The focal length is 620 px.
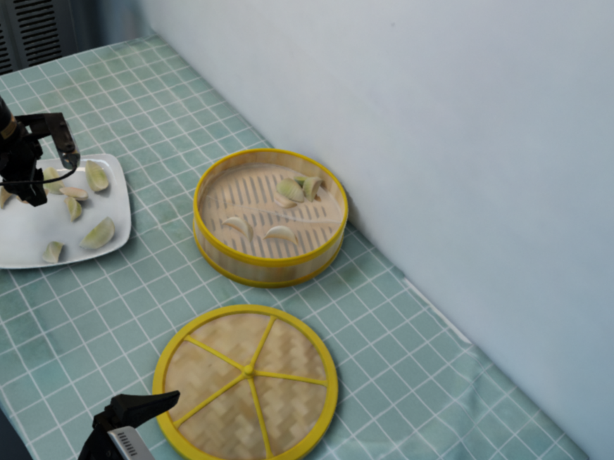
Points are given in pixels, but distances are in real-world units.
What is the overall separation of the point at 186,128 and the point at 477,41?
66.8cm

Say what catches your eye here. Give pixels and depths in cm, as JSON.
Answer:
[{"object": "bamboo steamer basket", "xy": [263, 278], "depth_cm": 98.2}, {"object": "green dumpling", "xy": [98, 234], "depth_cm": 100.0}, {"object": "bamboo steamer lid", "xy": [246, 356], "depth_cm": 87.7}]

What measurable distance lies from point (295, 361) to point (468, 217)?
1.054 feet

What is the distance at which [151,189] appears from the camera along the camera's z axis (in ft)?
3.639

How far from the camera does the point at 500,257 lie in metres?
0.848

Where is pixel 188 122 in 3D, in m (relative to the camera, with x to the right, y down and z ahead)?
(-0.236, -0.214, 1.240)

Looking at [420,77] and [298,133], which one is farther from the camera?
[298,133]

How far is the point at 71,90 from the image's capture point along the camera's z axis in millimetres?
1260

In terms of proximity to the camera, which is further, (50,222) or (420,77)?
(50,222)

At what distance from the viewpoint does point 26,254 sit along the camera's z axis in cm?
98.3

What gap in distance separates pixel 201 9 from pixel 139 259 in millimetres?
531

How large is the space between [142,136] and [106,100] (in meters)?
0.132

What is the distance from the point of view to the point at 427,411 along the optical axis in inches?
35.15

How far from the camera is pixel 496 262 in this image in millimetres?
858

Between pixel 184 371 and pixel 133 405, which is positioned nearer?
pixel 133 405

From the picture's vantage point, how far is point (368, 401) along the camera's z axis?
89.3cm

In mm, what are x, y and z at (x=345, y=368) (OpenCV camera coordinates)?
(58, 207, 925)

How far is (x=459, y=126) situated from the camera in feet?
2.650
